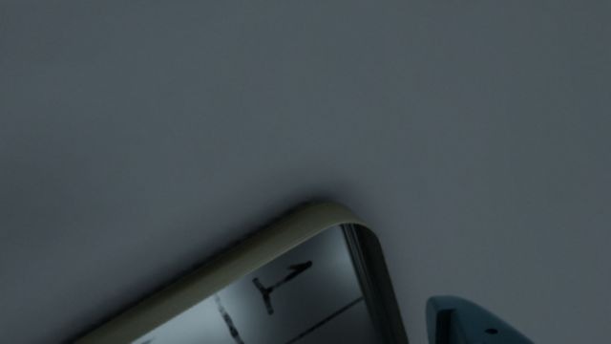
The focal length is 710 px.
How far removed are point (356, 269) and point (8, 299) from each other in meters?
0.115

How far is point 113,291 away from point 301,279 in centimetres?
6.4

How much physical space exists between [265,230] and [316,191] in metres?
0.022

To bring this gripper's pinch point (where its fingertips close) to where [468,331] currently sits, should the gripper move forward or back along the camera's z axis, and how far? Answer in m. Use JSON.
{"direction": "back", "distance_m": 0.017}

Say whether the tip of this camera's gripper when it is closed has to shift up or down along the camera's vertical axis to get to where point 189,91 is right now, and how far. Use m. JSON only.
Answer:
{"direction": "up", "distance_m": 0.043}

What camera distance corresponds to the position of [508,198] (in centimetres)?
27.8

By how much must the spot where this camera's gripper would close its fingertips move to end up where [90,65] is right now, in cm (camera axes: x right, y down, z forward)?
(-5.5, -4.8, 6.5)

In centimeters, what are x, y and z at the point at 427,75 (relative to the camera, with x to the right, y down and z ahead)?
(3.9, -3.1, 22.9)

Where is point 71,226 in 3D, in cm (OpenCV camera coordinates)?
(-6.3, 1.5, 19.2)

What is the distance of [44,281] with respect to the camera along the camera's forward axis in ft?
0.643

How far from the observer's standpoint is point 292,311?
0.807 ft

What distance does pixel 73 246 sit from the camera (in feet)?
0.641

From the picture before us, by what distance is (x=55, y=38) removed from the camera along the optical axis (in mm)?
168

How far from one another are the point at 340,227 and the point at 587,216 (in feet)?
0.437

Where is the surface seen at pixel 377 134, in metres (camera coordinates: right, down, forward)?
(0.023, -0.012, 0.230)

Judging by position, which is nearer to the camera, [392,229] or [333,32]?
[333,32]

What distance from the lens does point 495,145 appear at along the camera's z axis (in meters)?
0.261

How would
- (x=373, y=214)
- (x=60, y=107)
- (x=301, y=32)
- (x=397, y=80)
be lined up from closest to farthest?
1. (x=60, y=107)
2. (x=301, y=32)
3. (x=397, y=80)
4. (x=373, y=214)

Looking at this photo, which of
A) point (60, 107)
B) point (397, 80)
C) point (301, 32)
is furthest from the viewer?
point (397, 80)

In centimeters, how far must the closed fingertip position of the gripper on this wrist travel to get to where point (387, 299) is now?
15.1

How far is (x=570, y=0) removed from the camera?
245 mm

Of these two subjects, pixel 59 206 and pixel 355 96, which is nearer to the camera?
pixel 59 206

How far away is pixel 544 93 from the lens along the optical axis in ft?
0.854

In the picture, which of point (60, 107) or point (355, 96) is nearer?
point (60, 107)

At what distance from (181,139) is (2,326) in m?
0.071

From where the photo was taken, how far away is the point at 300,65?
20.4cm
